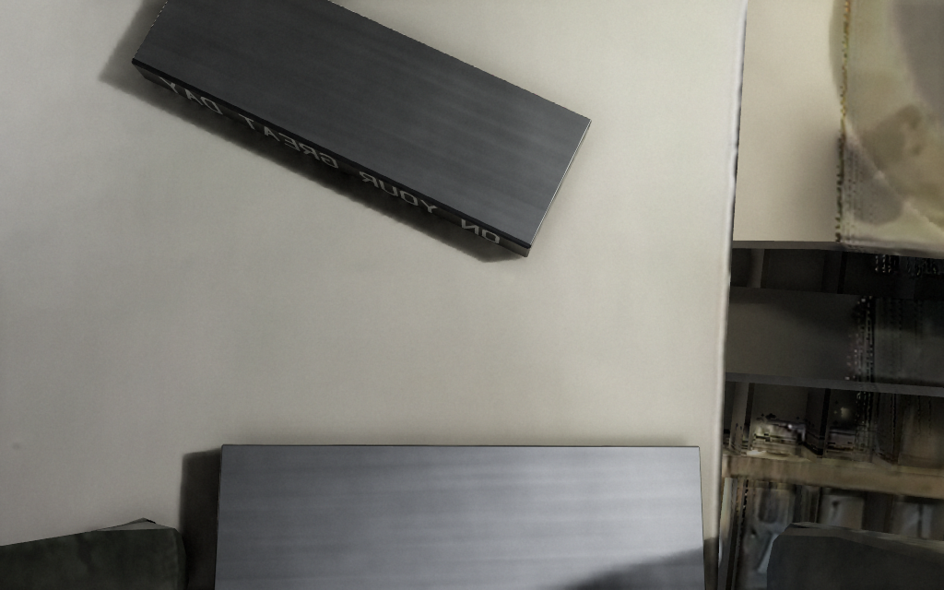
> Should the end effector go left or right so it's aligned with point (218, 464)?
I'd say left.
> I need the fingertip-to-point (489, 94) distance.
It measures 2.5 inches.
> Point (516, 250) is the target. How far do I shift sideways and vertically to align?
Correction is 0.3 inches right and 1.0 inches up.
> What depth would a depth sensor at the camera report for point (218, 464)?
5.2 inches, roughly.
